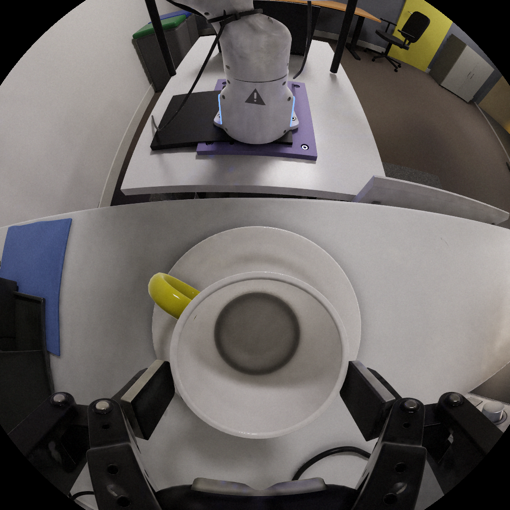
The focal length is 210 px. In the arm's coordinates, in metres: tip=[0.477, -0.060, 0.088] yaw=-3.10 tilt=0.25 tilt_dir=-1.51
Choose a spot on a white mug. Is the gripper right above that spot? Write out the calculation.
White mug: pixel (228, 331)
Spot straight below the gripper: (256, 344)
Error right in the picture ≈ -0.025 m
Error up in the picture ≈ 0.011 m
Picture right, in the arm's axes = (cos(yaw), sin(yaw)) = (cos(-3.10), sin(-3.10)) = (-0.999, -0.042)
Picture up, in the arm's axes = (-sin(yaw), cos(yaw)) = (0.042, -0.999)
Move = error right × picture right + error up × picture up = -0.025 × (-0.999, -0.042) + 0.011 × (0.042, -0.999) = (0.025, -0.010) m
Target = tip + move = (0.477, -0.060) + (0.025, -0.010) = (0.502, -0.070) m
Distance to move = √(0.025² + (-0.010)²) = 0.027 m
Lined up (within 0.02 m)? 0.027 ≥ 0.02, so no
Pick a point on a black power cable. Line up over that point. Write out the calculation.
Black power cable: pixel (309, 463)
Spot straight below the gripper: (256, 344)
Error right in the picture ≈ 0.056 m
Error up in the picture ≈ -0.147 m
Picture right, in the arm's axes = (cos(yaw), sin(yaw)) = (cos(-3.10), sin(-3.10)) = (-0.999, -0.042)
Picture up, in the arm's axes = (-sin(yaw), cos(yaw)) = (0.042, -0.999)
Move = error right × picture right + error up × picture up = 0.056 × (-0.999, -0.042) + (-0.147) × (0.042, -0.999) = (-0.062, 0.145) m
Target = tip + move = (0.477, -0.060) + (-0.062, 0.145) = (0.415, 0.085) m
Distance to move = √((-0.062)² + 0.145²) = 0.158 m
Lined up before moving (within 0.02 m)? 0.158 ≥ 0.02, so no
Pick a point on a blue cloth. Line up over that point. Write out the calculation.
Blue cloth: pixel (43, 256)
Spot straight below the gripper: (256, 344)
Error right in the picture ≈ -0.312 m
Error up in the picture ≈ 0.080 m
Picture right, in the arm's axes = (cos(yaw), sin(yaw)) = (cos(-3.10), sin(-3.10)) = (-0.999, -0.042)
Picture up, in the arm's axes = (-sin(yaw), cos(yaw)) = (0.042, -0.999)
Move = error right × picture right + error up × picture up = -0.312 × (-0.999, -0.042) + 0.080 × (0.042, -0.999) = (0.315, -0.067) m
Target = tip + move = (0.477, -0.060) + (0.315, -0.067) = (0.792, -0.127) m
Distance to move = √(0.315² + (-0.067)²) = 0.322 m
Lined up before moving (within 0.02 m)? 0.322 ≥ 0.02, so no
